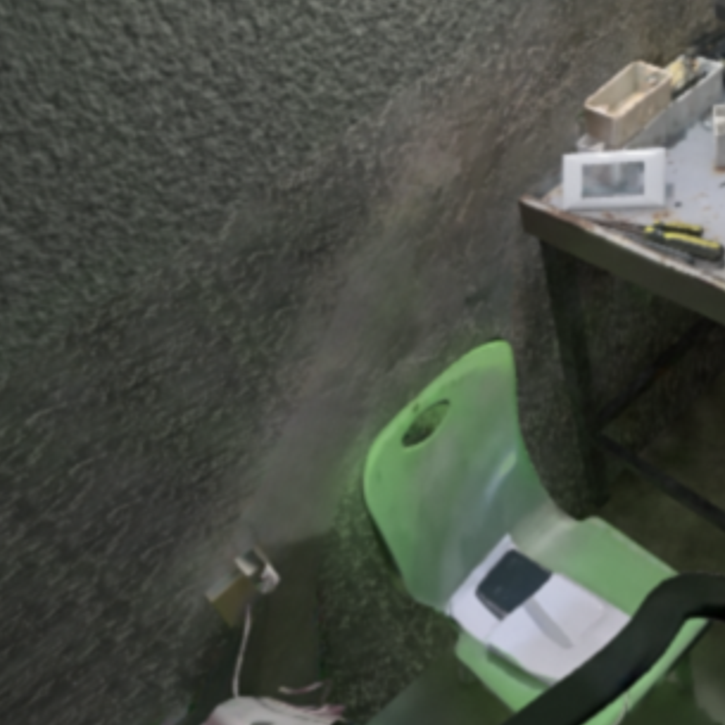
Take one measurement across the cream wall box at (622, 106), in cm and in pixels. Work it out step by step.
True size ≈ 11.9 cm
Opposite edges: (589, 135), (666, 71)
Apparent size = √((666 - 589)² + (135 - 71)²) = 100 px
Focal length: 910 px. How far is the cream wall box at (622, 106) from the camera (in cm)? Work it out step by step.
Depth = focal length × true size / apparent size = 910 × 11.9 / 100 = 108.3 cm
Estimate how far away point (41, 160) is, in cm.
74.1
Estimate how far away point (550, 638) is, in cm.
116.6
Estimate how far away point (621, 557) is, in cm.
123.7
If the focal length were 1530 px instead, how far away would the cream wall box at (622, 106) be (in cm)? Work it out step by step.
Depth = focal length × true size / apparent size = 1530 × 11.9 / 100 = 182.1 cm
